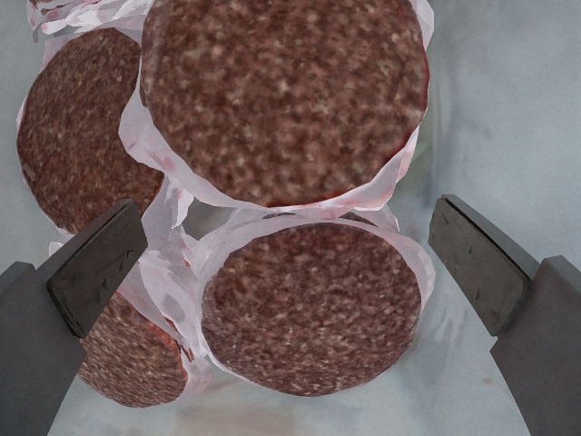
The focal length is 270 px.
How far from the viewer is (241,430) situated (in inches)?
5.62

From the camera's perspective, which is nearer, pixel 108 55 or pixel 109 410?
pixel 108 55

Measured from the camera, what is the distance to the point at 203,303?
0.432 feet

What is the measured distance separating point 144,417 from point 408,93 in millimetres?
251

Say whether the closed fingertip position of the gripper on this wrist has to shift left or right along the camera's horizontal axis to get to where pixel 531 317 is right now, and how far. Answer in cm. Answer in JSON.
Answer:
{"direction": "right", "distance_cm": 4.5}

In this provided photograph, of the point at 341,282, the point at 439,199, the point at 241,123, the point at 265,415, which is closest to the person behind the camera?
the point at 439,199

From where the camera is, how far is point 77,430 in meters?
0.113

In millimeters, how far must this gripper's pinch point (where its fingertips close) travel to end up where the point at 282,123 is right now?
41

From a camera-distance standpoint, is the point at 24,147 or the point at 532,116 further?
the point at 24,147

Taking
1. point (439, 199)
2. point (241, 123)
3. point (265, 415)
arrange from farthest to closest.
1. point (265, 415)
2. point (241, 123)
3. point (439, 199)

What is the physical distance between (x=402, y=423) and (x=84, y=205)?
0.246 meters

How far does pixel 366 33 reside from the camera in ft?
0.272

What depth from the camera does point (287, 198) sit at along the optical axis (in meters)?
0.101

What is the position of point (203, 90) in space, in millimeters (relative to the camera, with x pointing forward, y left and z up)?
(90, 32, 47)

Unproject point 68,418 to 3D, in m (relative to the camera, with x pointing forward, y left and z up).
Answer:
(0.119, 0.174, -0.157)

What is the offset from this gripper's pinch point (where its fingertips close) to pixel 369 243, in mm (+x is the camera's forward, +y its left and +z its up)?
(51, -39, -11)

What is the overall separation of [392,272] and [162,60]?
0.467 ft

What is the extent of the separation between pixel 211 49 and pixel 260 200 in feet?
0.202

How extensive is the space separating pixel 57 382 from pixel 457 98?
18.5 cm

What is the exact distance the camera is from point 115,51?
0.097m

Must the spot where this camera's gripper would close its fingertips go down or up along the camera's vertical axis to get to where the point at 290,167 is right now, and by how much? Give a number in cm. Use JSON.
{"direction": "up", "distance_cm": 2.0}

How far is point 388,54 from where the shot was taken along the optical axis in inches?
3.39

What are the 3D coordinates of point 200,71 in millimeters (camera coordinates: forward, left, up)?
(88, 34, 55)

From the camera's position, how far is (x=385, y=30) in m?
0.083

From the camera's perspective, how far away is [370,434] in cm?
13.6

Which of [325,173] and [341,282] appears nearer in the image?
[325,173]

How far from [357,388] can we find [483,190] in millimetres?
163
